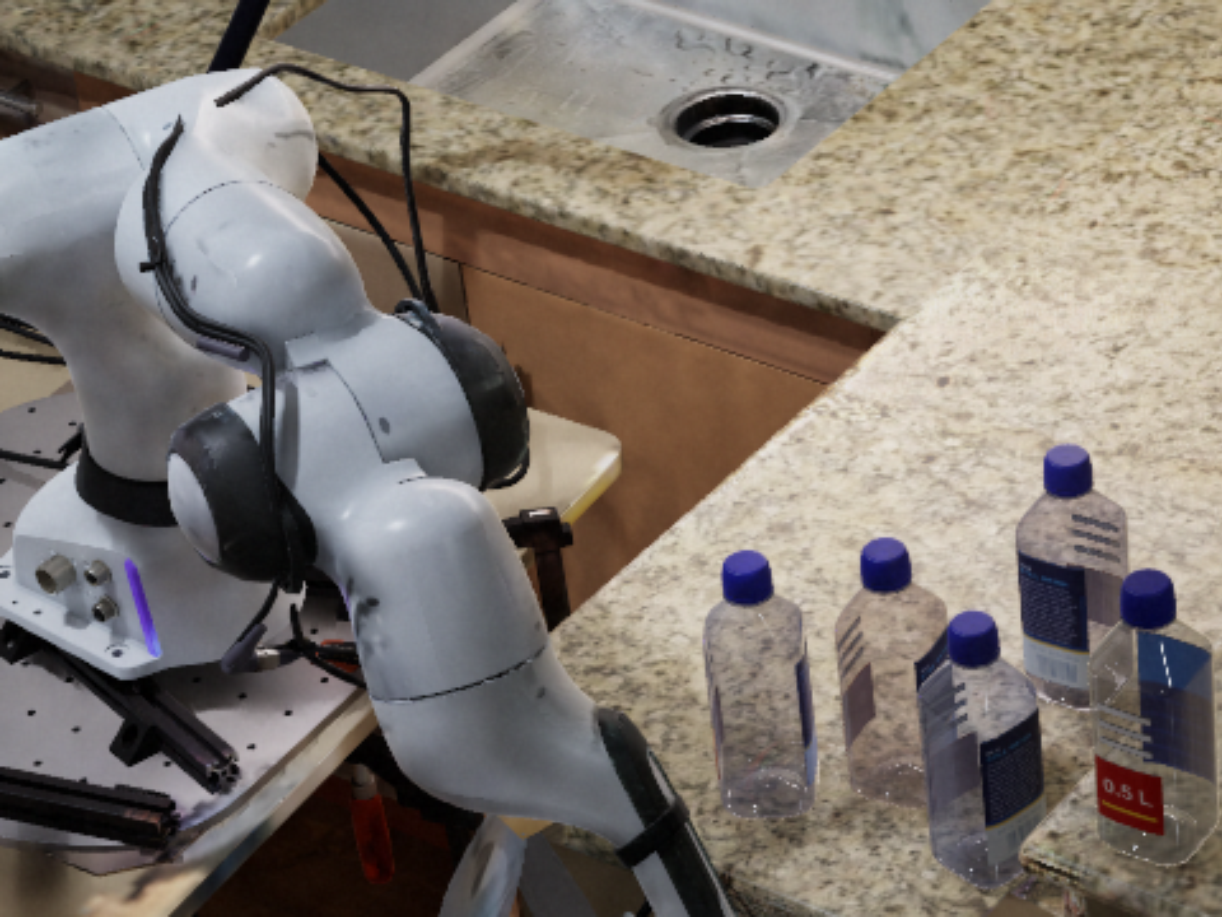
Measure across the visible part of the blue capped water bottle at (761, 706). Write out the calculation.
Physical span ≈ 6.3 cm
Edge pixels: (710, 712), (812, 701)
Span in the image = sqrt((812 - 710)^2 + (712 - 701)^2) = 103 px
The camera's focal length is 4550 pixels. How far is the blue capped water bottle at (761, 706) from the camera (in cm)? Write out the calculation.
Depth = focal length * physical span / span in the image = 4550 * 6.3 / 103 = 278.3 cm
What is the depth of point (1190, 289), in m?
3.278
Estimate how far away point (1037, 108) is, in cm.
349.7
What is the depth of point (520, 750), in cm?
261.9
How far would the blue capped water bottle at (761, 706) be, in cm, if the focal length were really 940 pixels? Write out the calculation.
Depth = focal length * physical span / span in the image = 940 * 6.3 / 103 = 57.5 cm
